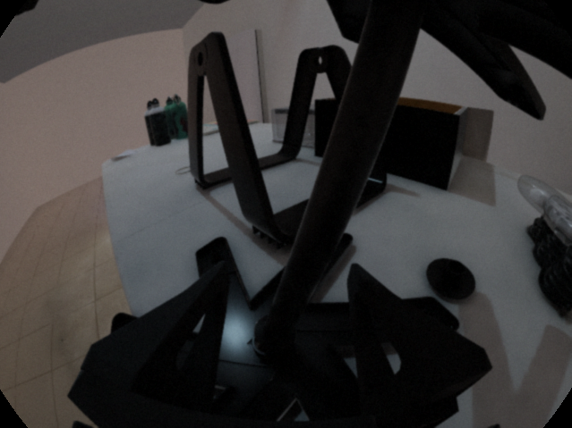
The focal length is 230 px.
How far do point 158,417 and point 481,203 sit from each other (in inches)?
16.24

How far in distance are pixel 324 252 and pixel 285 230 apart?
5.99 inches

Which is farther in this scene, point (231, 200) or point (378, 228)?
point (231, 200)

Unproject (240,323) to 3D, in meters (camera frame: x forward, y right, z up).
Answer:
(0.152, -0.033, -0.079)

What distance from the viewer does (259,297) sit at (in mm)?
169

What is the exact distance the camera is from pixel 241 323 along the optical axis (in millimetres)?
152

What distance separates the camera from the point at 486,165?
1.368 feet

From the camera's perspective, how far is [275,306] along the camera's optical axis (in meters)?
0.102

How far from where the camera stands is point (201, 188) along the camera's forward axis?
384mm

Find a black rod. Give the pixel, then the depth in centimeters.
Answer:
(331, 191), 6.6 centimeters

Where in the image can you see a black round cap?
(448, 277)

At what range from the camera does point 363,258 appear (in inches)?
8.08

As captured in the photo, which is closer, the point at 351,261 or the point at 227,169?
the point at 351,261

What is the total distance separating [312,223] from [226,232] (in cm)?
20.2

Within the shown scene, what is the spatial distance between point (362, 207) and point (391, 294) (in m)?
0.222

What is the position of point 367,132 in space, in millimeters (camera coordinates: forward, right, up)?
(55, 21, 21)

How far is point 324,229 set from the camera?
0.238ft

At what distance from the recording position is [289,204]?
308mm

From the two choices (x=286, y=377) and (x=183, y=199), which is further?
(x=183, y=199)
